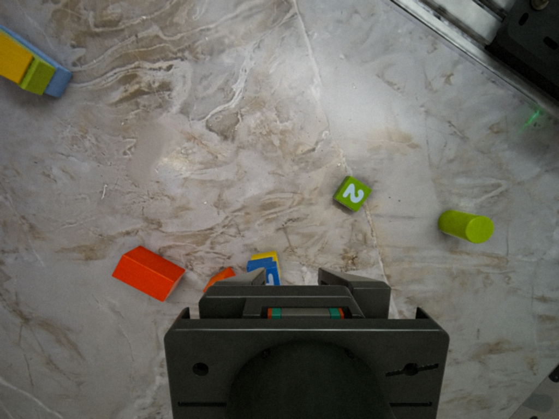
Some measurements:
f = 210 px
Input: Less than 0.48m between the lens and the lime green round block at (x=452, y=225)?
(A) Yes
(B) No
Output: (A)
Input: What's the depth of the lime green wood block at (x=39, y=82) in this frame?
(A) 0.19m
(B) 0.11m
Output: (A)
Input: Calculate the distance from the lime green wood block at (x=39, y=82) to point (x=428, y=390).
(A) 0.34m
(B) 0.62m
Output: (A)
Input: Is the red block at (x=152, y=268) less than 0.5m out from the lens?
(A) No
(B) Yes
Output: (B)
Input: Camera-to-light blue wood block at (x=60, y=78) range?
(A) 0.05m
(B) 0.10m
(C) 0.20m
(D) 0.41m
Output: (C)
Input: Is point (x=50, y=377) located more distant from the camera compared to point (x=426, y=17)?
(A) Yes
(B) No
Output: (A)
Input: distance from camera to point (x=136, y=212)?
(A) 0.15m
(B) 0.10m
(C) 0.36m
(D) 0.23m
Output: (D)
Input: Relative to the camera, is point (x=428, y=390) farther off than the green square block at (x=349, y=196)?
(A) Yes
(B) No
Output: (B)
